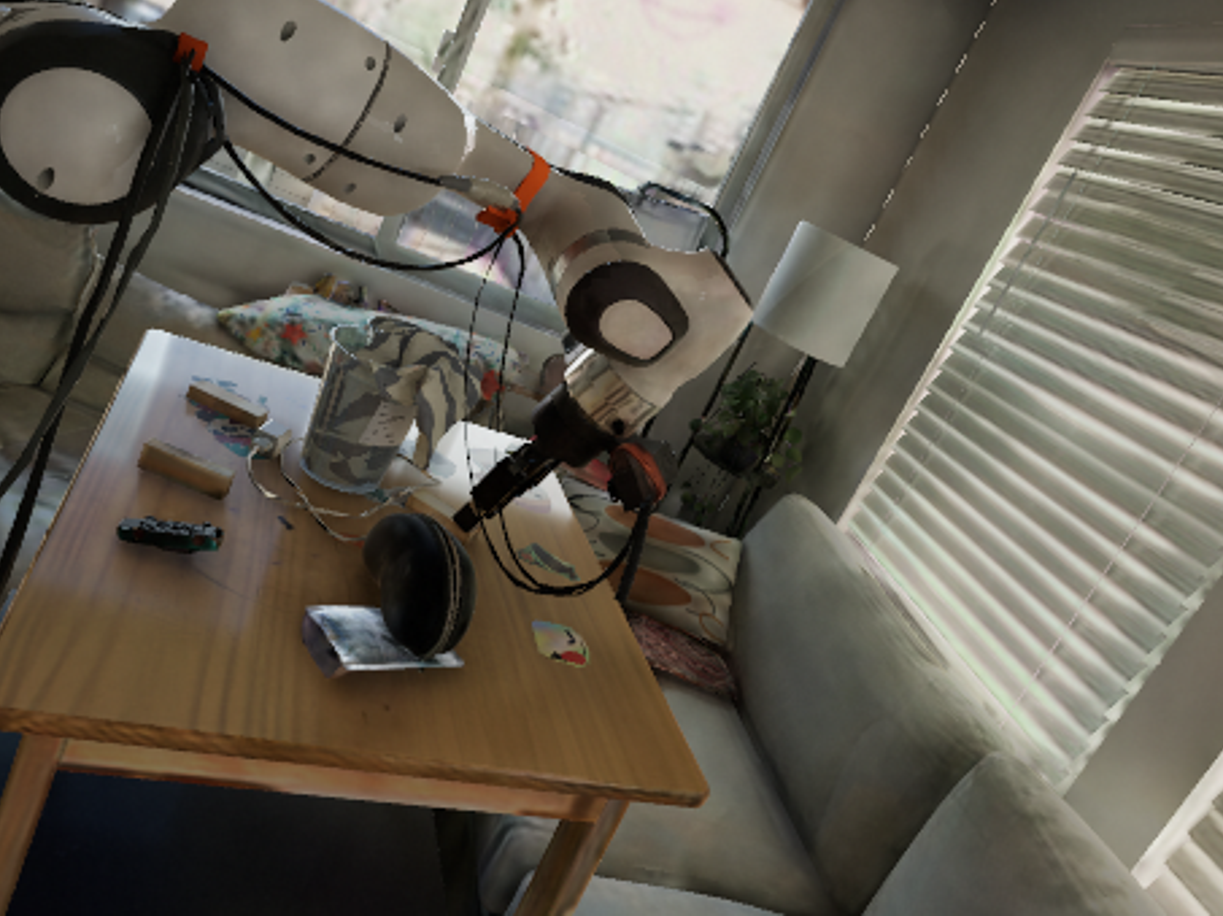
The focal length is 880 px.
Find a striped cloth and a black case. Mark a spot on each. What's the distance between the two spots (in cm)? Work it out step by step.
Striped cloth: pixel (422, 371), depth: about 81.2 cm
Black case: pixel (419, 547), depth: about 67.5 cm
Difference in the image plane: about 13.8 cm
Depth difference = 81.2 - 67.5 = 13.7 cm
Total distance = sqrt(difference in the image plane^2 + depth difference^2) = sqrt(13.8^2 + 13.7^2) = 19.4 cm
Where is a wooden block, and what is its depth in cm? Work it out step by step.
Position in the image: (220, 485)
Opposite edges: (141, 451), (229, 486)
Size in pixels = sqrt((229 - 141)^2 + (486 - 451)^2) = 95 px
Actual size: about 7.7 cm
Distance from the camera = focal length * actual size / size in pixels = 880 * 7.7 / 95 = 71.3 cm
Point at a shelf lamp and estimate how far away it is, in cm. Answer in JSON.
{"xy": [830, 312], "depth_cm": 214.6}
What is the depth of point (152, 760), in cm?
56.9
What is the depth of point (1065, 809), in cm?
123.3
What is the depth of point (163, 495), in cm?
72.4
